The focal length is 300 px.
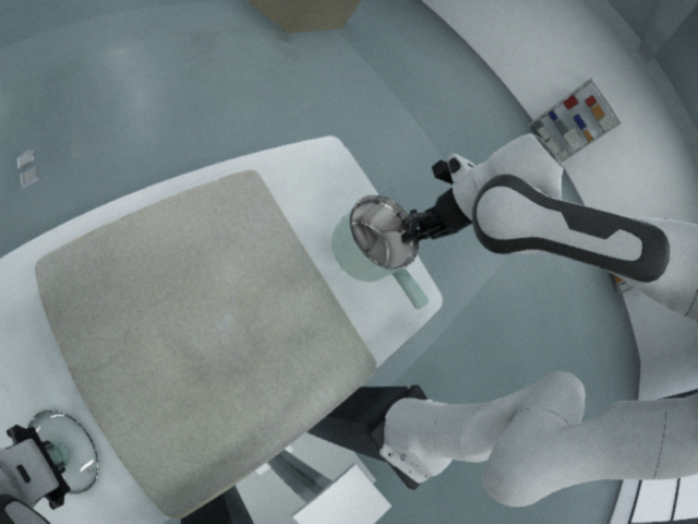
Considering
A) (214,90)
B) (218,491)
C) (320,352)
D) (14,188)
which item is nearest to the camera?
(218,491)

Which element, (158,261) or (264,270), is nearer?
(158,261)

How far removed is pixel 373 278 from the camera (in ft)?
1.97

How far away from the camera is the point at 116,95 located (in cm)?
127.6

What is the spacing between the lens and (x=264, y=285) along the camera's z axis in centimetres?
55.0

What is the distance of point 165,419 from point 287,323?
0.931ft

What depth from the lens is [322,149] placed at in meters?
0.81

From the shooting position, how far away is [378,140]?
2.23m

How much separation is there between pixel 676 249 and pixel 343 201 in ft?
2.33

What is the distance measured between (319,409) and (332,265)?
320mm

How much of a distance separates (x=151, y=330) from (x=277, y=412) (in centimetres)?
25.9

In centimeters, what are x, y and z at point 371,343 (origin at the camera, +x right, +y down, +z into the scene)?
(5.1, 18.5, 66.9)

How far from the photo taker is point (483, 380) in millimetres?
1886

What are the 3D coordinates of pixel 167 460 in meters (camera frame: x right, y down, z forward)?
(-0.293, 0.320, 0.353)

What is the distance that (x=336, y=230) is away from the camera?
23.62 inches

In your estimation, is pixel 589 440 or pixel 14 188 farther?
pixel 14 188

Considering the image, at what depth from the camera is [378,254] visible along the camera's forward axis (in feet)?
2.19
